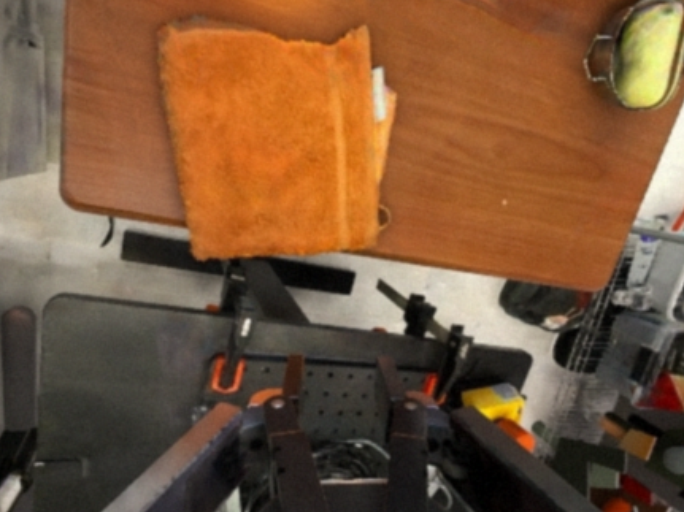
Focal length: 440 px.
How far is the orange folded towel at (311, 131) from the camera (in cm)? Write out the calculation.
True span ~ 18.9 cm
Opposite edges: (169, 139), (390, 128)
Span in pixels = sqrt((390 - 169)**2 + (139 - 128)**2) = 221 px
Distance from the camera = focal length * true span / span in pixels = 440 * 18.9 / 221 = 37.6 cm
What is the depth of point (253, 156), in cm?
36.2
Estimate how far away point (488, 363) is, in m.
0.59
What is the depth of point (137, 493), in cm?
12.0
